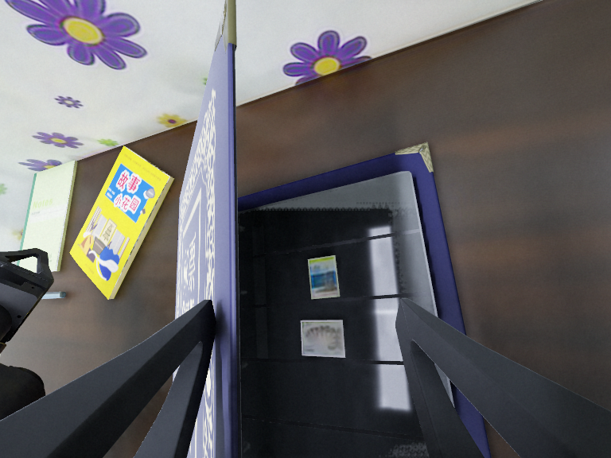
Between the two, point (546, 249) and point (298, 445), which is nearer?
point (546, 249)

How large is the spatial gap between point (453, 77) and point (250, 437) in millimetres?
405

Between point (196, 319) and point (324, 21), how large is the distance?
0.294 m

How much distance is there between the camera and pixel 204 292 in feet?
0.455

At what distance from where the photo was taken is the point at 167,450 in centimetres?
7.7

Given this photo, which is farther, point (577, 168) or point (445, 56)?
point (445, 56)

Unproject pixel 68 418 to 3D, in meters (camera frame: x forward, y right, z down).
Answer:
(0.047, -0.039, 0.031)

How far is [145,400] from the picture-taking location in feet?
0.205

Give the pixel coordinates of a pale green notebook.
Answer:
[38, 227]

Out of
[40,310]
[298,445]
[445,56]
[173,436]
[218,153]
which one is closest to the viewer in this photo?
[173,436]

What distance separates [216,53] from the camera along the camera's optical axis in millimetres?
140

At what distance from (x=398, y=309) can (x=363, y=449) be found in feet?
0.650

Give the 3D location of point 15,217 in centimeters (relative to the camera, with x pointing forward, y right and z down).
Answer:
(59.5, -61.8, -2.6)

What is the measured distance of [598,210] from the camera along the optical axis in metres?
0.216

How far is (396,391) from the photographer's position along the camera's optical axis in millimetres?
232

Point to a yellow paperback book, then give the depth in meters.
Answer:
(117, 201), 0.448 meters

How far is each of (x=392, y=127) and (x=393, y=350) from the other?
214 millimetres

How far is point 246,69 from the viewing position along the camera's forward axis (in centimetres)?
32.8

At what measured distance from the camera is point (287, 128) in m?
0.351
